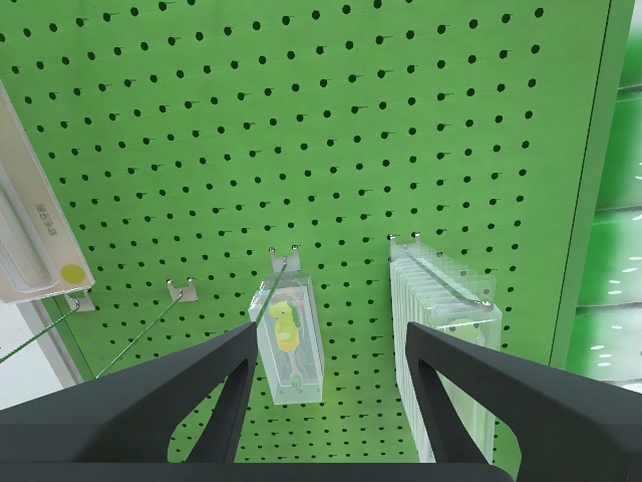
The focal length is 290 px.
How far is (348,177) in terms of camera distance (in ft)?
0.924

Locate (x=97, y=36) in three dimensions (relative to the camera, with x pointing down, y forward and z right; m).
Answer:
(-0.176, 0.251, -0.192)

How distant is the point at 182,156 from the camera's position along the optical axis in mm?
283

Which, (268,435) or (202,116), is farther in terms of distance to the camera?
(268,435)

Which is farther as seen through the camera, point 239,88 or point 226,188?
point 226,188

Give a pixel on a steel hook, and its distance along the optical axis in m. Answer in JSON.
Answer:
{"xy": [184, 291], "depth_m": 0.333}

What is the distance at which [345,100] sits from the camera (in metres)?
0.259

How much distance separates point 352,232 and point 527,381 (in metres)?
0.251

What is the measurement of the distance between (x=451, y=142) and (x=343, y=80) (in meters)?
0.112

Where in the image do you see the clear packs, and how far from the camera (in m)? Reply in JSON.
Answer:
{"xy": [293, 268], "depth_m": 0.311}

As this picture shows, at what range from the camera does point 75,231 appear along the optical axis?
316 millimetres

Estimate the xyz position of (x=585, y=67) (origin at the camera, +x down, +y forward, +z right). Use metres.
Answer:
(-0.143, 0.241, 0.219)

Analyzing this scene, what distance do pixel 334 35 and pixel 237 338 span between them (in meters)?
0.255

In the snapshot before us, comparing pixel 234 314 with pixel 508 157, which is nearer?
pixel 508 157

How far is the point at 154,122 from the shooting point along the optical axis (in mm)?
273

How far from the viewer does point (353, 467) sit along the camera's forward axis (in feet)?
0.107

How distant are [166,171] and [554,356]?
47.6cm

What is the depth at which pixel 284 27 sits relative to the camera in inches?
9.53

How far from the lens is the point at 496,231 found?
29.3 cm
